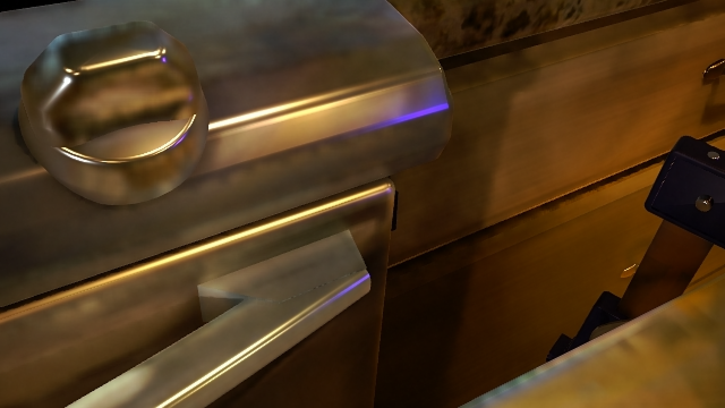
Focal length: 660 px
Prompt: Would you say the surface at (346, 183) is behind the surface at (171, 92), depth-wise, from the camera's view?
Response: Yep

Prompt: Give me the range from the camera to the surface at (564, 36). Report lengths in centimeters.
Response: 38.1

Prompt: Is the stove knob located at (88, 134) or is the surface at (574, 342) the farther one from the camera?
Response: surface at (574, 342)

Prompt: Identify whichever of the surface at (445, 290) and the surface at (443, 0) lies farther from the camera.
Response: surface at (445, 290)

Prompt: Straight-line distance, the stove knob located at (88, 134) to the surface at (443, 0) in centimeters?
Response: 17.5

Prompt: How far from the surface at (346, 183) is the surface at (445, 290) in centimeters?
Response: 25.5

